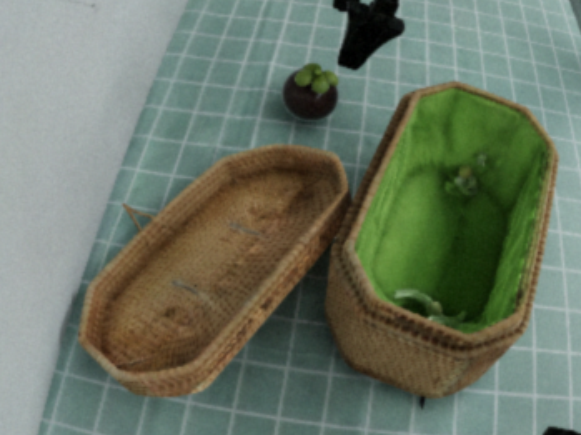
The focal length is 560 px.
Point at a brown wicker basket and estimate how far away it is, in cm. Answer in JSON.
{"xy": [458, 204], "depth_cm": 55.2}
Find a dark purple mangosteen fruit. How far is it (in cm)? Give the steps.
Pixel: (298, 89)
Edges: (309, 63), (309, 121)
Apparent size = 121 − 63 = 58 px
Real size ≈ 6.4 cm
Depth = focal length × real size ÷ apparent size = 560 × 6.4 ÷ 58 = 61.8 cm
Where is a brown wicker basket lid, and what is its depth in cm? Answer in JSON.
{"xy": [212, 232], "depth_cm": 52.4}
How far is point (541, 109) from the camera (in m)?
0.674
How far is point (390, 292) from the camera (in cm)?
49.8
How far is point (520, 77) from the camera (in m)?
0.704
